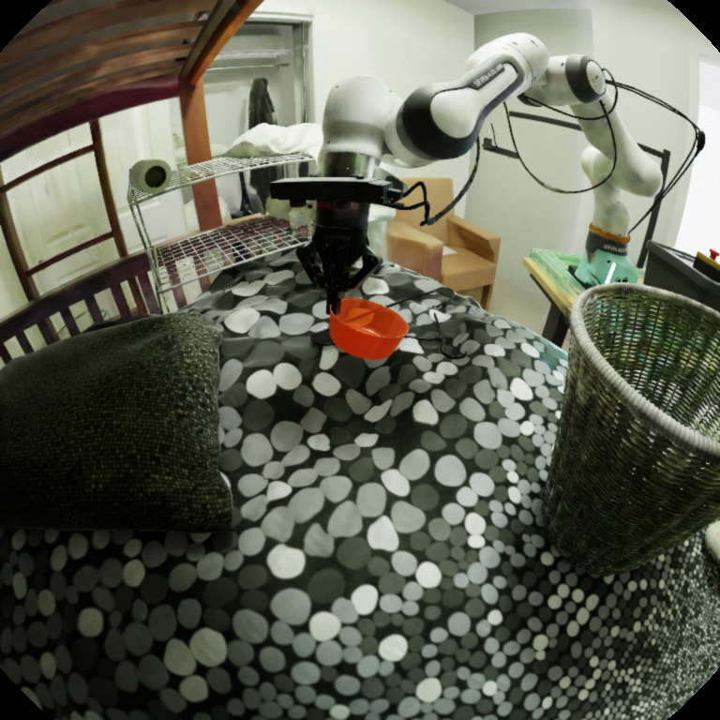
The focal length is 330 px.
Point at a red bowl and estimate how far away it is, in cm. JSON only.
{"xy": [378, 327], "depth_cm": 52.4}
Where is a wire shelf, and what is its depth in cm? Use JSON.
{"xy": [299, 157], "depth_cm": 59.4}
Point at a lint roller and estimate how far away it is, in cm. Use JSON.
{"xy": [148, 172], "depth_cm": 40.2}
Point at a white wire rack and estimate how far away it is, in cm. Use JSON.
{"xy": [157, 285], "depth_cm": 54.1}
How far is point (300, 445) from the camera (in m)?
0.458
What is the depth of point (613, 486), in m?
0.186
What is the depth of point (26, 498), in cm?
24.2
